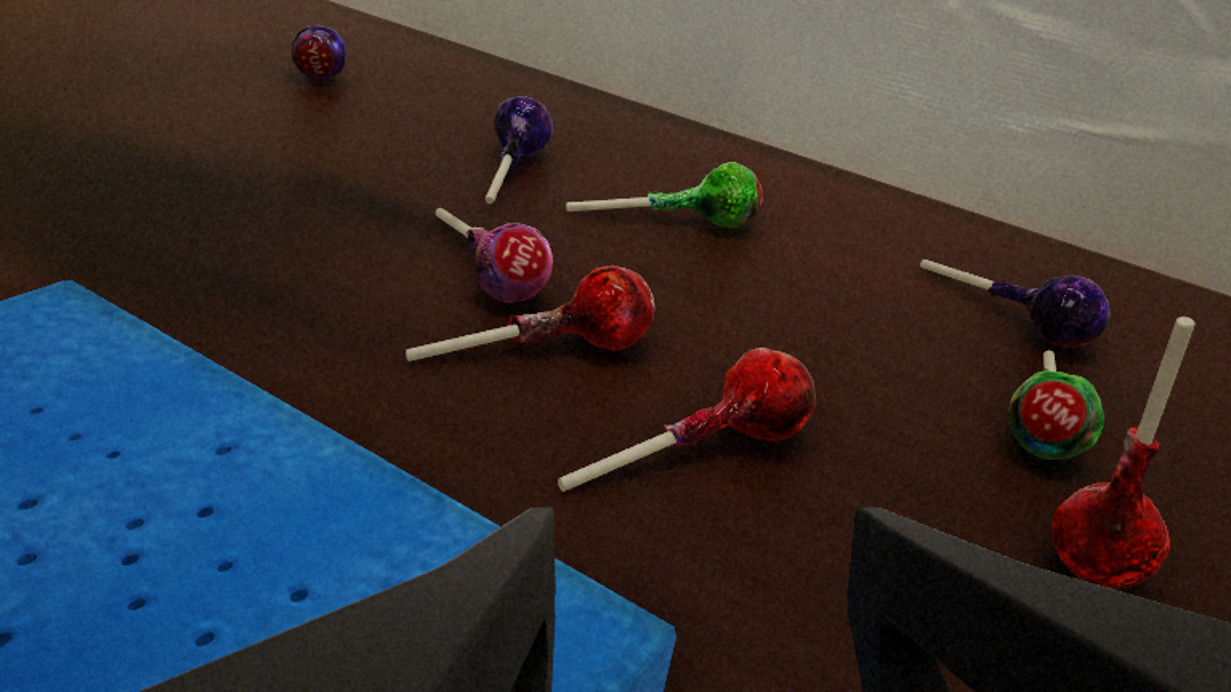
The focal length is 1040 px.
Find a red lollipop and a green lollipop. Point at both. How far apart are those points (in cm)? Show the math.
Red lollipop: at (763, 385), depth ≈ 28.4 cm
Green lollipop: at (1044, 402), depth ≈ 30.0 cm
Difference in the image plane ≈ 8.3 cm
Depth difference = 30.0 − 28.4 = 1.6 cm
Total distance = √(difference in the image plane² + depth difference²) = √(8.3² + 1.6²) = 8.5 cm
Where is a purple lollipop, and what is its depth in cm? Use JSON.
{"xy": [1077, 321], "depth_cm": 36.5}
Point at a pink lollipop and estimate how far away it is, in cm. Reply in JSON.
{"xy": [499, 260], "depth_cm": 33.3}
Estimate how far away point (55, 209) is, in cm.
36.1
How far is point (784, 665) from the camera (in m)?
0.225
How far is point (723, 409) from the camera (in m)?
0.286
